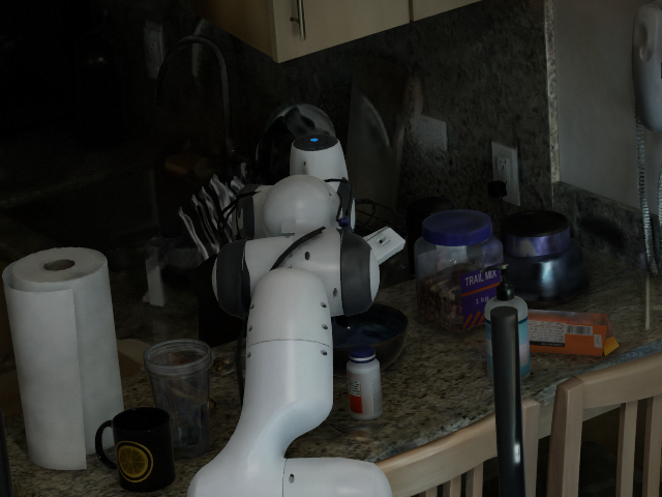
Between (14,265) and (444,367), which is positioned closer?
(14,265)

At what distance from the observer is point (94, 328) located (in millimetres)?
3342

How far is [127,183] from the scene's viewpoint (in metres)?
4.977

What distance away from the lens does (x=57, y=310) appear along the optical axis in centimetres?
327.6

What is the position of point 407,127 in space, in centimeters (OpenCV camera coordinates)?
(14.5, -23.0, 437.4)

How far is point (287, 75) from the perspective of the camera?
467.7 centimetres

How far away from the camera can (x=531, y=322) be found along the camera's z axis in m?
3.651

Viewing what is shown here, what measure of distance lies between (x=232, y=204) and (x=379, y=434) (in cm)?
40.5

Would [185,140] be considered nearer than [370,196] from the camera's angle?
No

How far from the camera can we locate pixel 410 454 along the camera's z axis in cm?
316.6

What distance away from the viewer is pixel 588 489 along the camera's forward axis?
3.882 metres

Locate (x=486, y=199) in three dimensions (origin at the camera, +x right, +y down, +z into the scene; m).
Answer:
(0.287, -0.091, 4.225)

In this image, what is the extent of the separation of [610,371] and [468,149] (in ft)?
3.100

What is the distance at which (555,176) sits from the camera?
4052mm

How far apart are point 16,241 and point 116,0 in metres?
0.825

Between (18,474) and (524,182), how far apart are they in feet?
3.924

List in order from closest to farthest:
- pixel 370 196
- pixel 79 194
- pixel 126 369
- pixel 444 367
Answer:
pixel 444 367 < pixel 126 369 < pixel 370 196 < pixel 79 194
